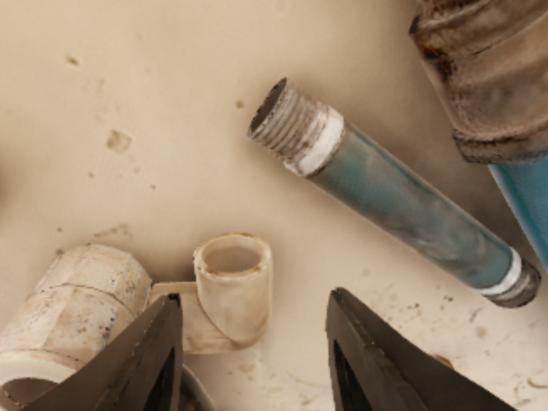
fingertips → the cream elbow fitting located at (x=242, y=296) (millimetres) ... 19
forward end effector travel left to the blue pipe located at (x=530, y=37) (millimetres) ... 9
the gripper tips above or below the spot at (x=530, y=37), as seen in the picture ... below
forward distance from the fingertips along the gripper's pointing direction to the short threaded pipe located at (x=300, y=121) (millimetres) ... 24
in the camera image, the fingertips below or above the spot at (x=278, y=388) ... above
